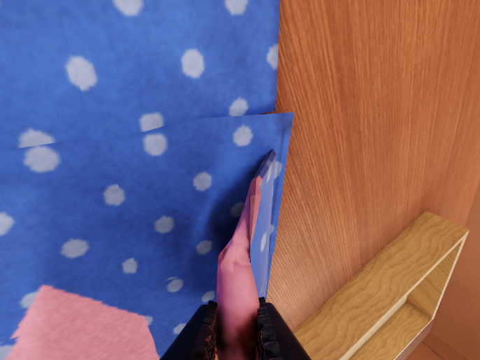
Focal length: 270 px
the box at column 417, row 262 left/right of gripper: right
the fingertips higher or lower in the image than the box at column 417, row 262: lower
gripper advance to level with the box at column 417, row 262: 15.9 centimeters
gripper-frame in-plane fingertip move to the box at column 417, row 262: right by 17.4 centimeters, down by 8.3 centimeters
